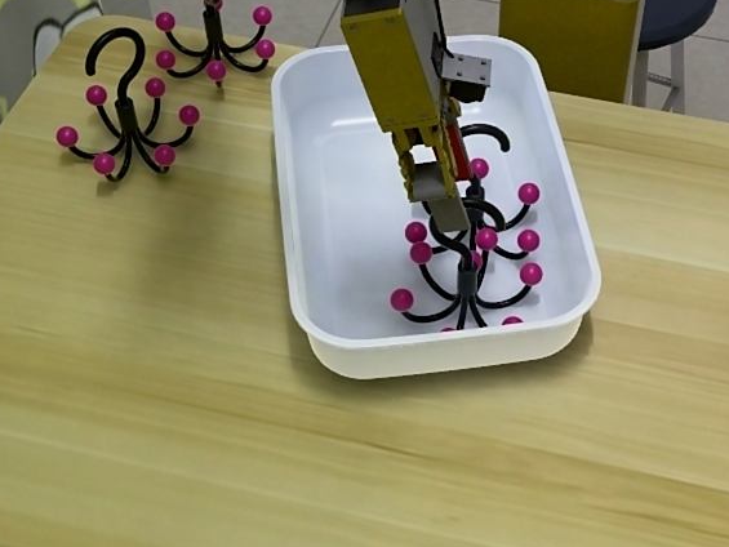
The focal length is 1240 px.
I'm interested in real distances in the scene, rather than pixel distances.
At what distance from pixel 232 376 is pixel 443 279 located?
0.653 ft

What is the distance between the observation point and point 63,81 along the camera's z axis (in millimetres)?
1265

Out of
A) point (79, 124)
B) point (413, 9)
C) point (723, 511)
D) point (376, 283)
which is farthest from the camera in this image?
point (79, 124)

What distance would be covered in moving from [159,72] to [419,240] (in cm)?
37.4

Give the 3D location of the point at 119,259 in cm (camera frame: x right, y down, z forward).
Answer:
(-21.4, -1.2, 110.7)

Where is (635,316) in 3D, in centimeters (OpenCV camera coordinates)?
(23.1, 3.7, 104.2)

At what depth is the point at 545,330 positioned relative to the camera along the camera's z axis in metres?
0.961

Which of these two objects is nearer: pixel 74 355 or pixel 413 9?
pixel 413 9

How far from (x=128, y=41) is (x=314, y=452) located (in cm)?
54.4

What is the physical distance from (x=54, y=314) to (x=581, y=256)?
0.445 m

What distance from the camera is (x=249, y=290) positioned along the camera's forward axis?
1.078 meters

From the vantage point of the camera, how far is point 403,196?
1141mm

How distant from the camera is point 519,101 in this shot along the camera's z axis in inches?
46.53

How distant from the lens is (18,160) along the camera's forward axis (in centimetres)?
119.4

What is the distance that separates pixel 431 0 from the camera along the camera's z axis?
841 millimetres

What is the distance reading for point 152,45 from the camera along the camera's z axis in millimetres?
1298

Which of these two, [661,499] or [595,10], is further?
[595,10]
